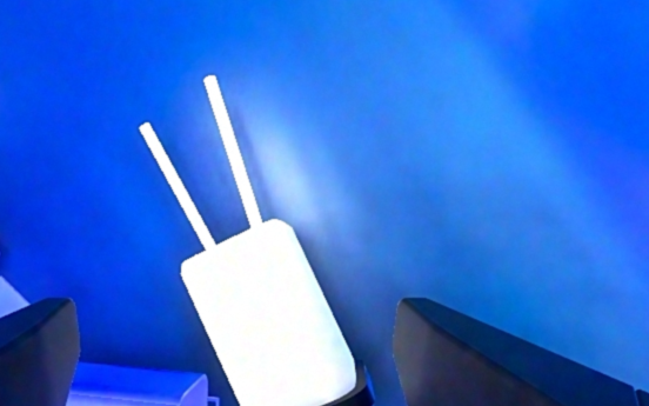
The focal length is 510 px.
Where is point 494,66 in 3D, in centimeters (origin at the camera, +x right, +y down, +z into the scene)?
(3.7, -3.0, 12.9)

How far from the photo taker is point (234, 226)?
0.127m

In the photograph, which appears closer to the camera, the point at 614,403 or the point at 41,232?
the point at 614,403

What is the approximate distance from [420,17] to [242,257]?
0.071 metres

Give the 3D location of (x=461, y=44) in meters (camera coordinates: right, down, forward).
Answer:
(0.030, -0.035, 0.129)

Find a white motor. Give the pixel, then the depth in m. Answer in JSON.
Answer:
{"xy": [267, 278], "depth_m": 0.099}

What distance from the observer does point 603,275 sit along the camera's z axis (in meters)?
0.124

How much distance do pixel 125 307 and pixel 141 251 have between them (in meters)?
0.016

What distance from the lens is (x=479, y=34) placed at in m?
0.129

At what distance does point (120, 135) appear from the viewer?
5.11 inches

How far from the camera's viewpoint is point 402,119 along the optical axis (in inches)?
5.05

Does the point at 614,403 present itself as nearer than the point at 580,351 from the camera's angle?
Yes

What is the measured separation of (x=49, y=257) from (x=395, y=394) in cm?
9.6

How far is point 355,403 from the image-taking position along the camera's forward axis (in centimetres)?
9.6

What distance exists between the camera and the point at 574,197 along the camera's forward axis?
0.126 meters

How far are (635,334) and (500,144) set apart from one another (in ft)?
0.166

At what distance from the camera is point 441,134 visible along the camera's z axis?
12.8cm
